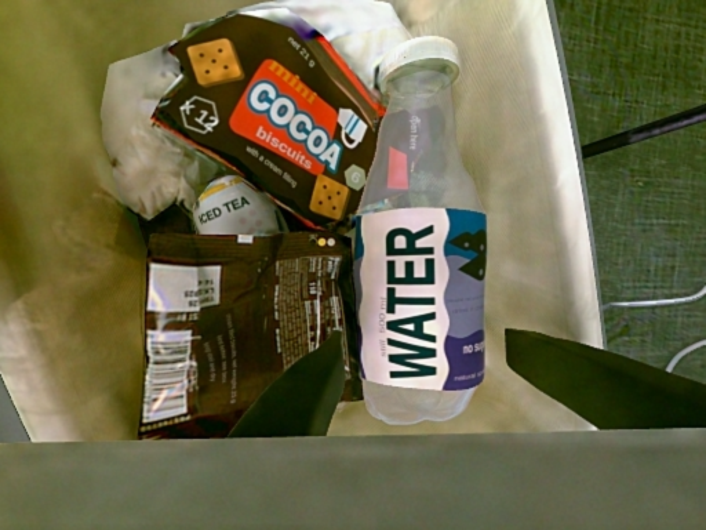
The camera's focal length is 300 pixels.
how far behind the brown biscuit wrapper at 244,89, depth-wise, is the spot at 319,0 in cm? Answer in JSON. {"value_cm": 3.0}
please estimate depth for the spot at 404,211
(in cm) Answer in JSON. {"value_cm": 14.8}
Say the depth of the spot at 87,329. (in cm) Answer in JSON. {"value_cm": 12.0}
